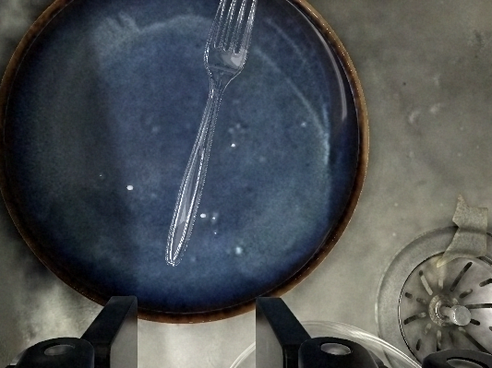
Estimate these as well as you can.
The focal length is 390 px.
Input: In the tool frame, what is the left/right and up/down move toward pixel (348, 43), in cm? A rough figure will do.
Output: Right 10 cm / up 14 cm.
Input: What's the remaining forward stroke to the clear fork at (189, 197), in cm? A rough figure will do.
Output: 12 cm.
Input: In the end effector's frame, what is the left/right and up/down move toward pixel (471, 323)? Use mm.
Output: Right 190 mm / down 51 mm.
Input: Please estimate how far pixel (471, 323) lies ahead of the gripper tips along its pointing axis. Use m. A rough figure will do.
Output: 0.16 m.
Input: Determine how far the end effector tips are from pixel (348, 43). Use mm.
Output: 231 mm.
